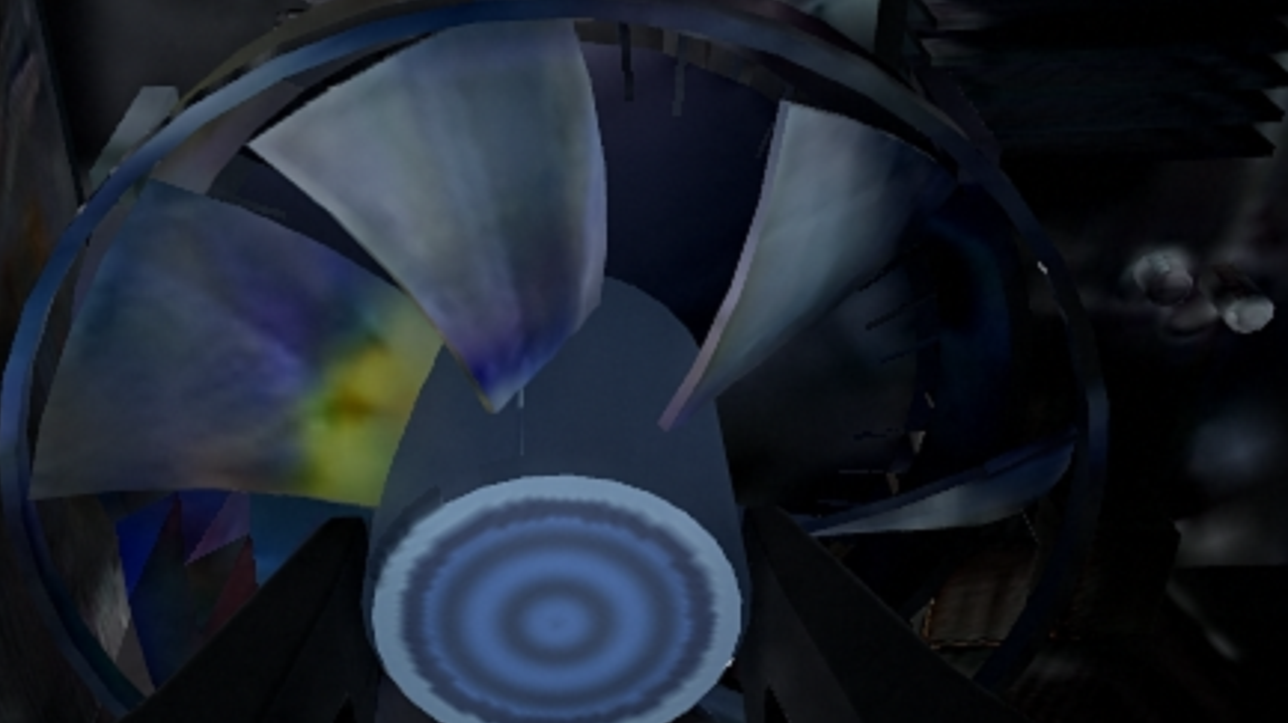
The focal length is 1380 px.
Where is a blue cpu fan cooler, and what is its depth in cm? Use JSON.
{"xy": [382, 257], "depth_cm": 10.0}
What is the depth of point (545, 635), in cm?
10.9
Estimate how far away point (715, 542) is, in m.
0.105
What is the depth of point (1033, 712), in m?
0.198
